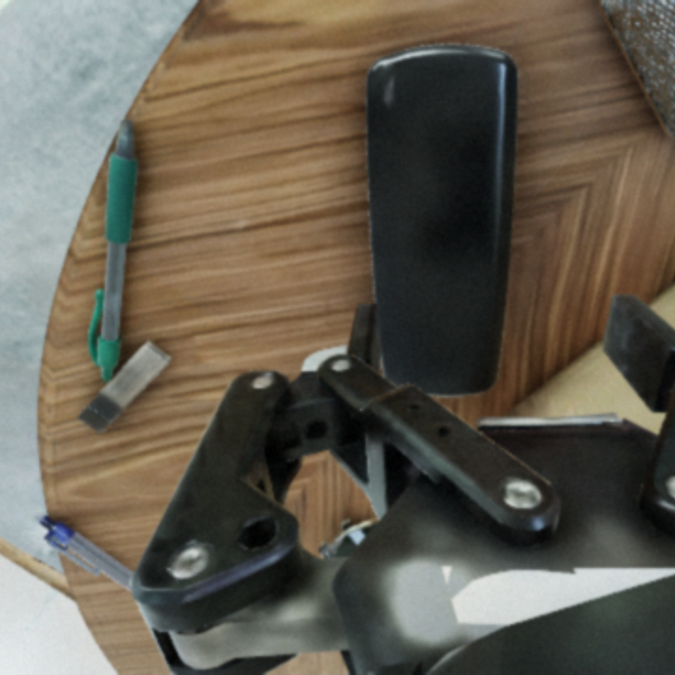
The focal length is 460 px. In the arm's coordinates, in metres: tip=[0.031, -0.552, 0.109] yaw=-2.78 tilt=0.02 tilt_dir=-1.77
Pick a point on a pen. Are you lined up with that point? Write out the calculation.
Pen: at (79, 546)
Where the gripper would land: (470, 275)
Error right in the image ≈ -0.260 m
Error up in the image ≈ -0.196 m
Image right, in the arm's axes = (cos(yaw), sin(yaw)) = (cos(-2.78), sin(-2.78)) = (-0.935, -0.354)
Image up, in the arm's axes = (-sin(yaw), cos(yaw)) = (0.354, -0.935)
Move = error right × image right + error up × image up = -0.260 × (-0.935, -0.354) + (-0.196) × (0.354, -0.935) = (0.174, 0.275) m
Target = tip + move = (0.031, -0.552) + (0.174, 0.275) = (0.205, -0.277) m
Distance to move = √(0.174² + 0.275²) = 0.325 m
Lined up (within 0.02 m)? 0.325 ≥ 0.02, so no
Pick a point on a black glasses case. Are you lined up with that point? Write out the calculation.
Black glasses case: at (422, 143)
Where the gripper would land: (470, 275)
Error right in the image ≈ -0.020 m
Error up in the image ≈ 0.055 m
Image right, in the arm's axes = (cos(yaw), sin(yaw)) = (cos(-2.78), sin(-2.78)) = (-0.935, -0.354)
Image up, in the arm's axes = (-sin(yaw), cos(yaw)) = (0.354, -0.935)
Move = error right × image right + error up × image up = -0.020 × (-0.935, -0.354) + 0.055 × (0.354, -0.935) = (0.038, -0.044) m
Target = tip + move = (0.031, -0.552) + (0.038, -0.044) = (0.069, -0.596) m
Distance to move = √(0.038² + (-0.044)²) = 0.058 m
Lined up (within 0.02 m)? 0.058 ≥ 0.02, so no
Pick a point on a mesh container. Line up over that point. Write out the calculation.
Mesh container: at (651, 27)
Where the gripper would land: (470, 275)
Error right in the image ≈ 0.055 m
Error up in the image ≈ 0.089 m
Image right, in the arm's axes = (cos(yaw), sin(yaw)) = (cos(-2.78), sin(-2.78)) = (-0.935, -0.354)
Image up, in the arm's axes = (-sin(yaw), cos(yaw)) = (0.354, -0.935)
Move = error right × image right + error up × image up = 0.055 × (-0.935, -0.354) + 0.089 × (0.354, -0.935) = (-0.020, -0.103) m
Target = tip + move = (0.031, -0.552) + (-0.020, -0.103) = (0.011, -0.655) m
Distance to move = √((-0.020)² + (-0.103)²) = 0.105 m
Already lined up (within 0.02 m)? 0.105 ≥ 0.02, so no
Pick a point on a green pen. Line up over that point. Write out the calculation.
Green pen: at (113, 229)
Where the gripper would land: (470, 275)
Error right in the image ≈ -0.166 m
Error up in the image ≈ 0.021 m
Image right, in the arm's axes = (cos(yaw), sin(yaw)) = (cos(-2.78), sin(-2.78)) = (-0.935, -0.354)
Image up, in the arm's axes = (-sin(yaw), cos(yaw)) = (0.354, -0.935)
Move = error right × image right + error up × image up = -0.166 × (-0.935, -0.354) + 0.021 × (0.354, -0.935) = (0.163, 0.039) m
Target = tip + move = (0.031, -0.552) + (0.163, 0.039) = (0.194, -0.513) m
Distance to move = √(0.163² + 0.039²) = 0.168 m
Already lined up (within 0.02 m)? 0.168 ≥ 0.02, so no
